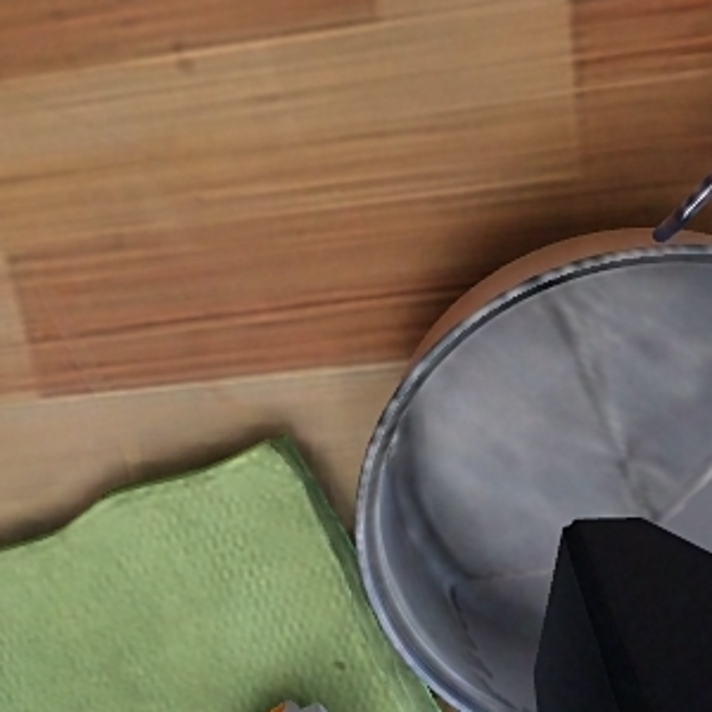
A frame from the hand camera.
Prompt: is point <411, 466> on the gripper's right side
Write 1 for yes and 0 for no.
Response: 1

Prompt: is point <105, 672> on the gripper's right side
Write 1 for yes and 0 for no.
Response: 0

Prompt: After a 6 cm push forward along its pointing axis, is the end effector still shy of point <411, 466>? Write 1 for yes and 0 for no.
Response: 1

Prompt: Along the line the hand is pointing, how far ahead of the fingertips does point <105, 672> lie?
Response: 8.1 cm.

